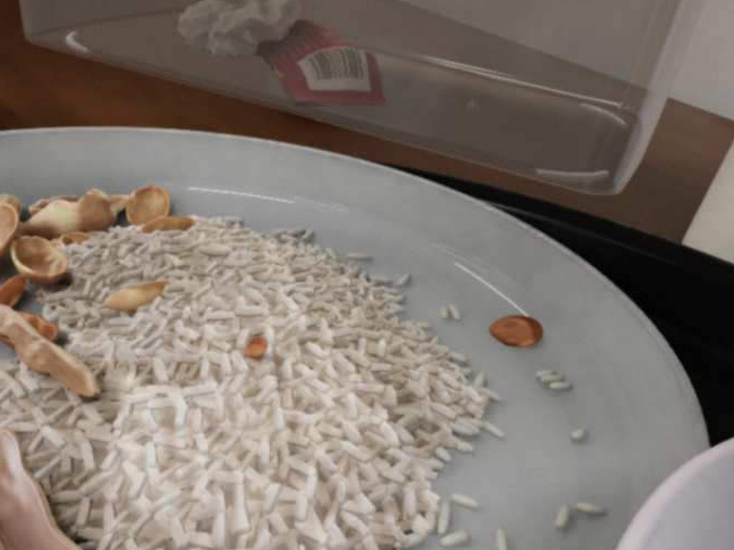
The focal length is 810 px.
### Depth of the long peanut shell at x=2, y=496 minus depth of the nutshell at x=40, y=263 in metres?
-0.060 m.

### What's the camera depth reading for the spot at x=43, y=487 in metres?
0.124 m.

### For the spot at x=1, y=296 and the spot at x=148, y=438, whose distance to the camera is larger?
The spot at x=1, y=296.

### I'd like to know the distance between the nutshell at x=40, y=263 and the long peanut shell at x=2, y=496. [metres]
0.073 m.

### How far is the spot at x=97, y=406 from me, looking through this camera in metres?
0.134 m.

